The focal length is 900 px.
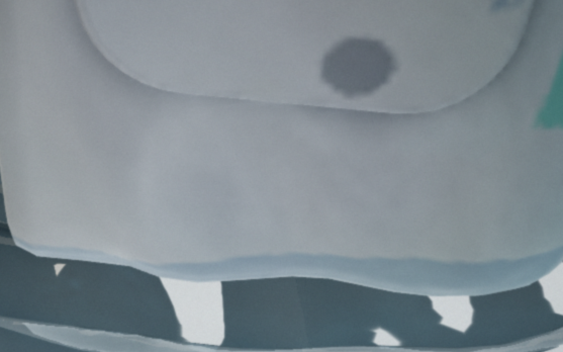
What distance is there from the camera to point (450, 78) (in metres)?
0.132

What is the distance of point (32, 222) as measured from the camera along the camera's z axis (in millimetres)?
161

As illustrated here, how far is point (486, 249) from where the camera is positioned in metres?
0.158

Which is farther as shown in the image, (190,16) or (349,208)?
(349,208)

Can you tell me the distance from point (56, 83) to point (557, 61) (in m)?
0.076

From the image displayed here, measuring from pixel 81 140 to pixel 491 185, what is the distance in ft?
0.221

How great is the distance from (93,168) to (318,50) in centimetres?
4.3

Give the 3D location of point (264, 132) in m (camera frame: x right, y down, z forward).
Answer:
(-0.003, -0.007, 0.140)

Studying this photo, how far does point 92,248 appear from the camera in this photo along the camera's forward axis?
6.40 inches

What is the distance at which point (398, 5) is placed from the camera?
0.125 m

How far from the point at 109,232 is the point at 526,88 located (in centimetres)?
7.3

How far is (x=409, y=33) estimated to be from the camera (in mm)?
128

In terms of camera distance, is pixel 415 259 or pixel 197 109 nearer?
pixel 197 109

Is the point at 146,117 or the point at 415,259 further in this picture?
the point at 415,259

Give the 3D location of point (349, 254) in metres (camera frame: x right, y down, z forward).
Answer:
(0.012, 0.014, 0.161)

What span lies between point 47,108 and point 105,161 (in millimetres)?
12

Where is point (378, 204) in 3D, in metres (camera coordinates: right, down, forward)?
(0.016, 0.005, 0.151)

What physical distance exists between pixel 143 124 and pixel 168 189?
0.042 ft

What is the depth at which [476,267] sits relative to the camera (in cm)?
16.1

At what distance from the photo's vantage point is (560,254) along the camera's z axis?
168mm

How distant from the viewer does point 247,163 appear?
0.477ft
